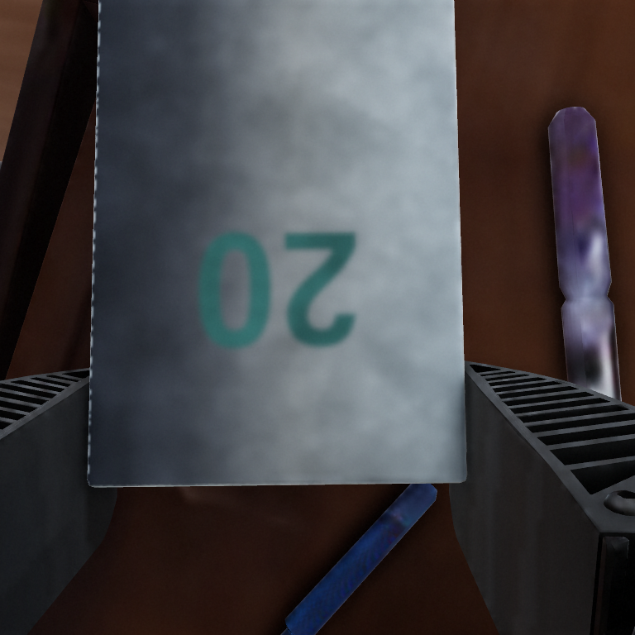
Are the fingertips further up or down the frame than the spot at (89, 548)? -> Up
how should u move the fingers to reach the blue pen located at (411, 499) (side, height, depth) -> Right 2.8 centimeters, then down 4.2 centimeters, then forward 6.6 centimeters
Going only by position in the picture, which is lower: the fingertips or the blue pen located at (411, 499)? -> The blue pen located at (411, 499)
